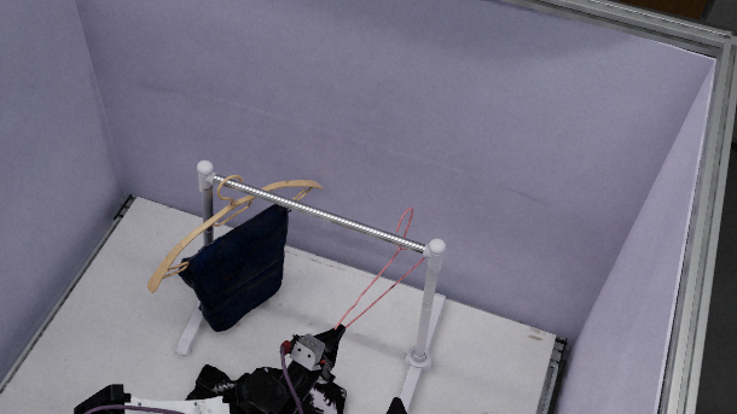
[request] Estimate how far the beige hanger @ (x=170, y=258) lies from the spot at (x=421, y=379) in the physical scene.
[reply] 0.63 m
[request] please estimate depth for the dark blue jeans @ (x=236, y=256)
[reply] 1.81 m
[request] how far away is the beige hanger @ (x=170, y=258) from the camera in this shot
[reply] 1.71 m
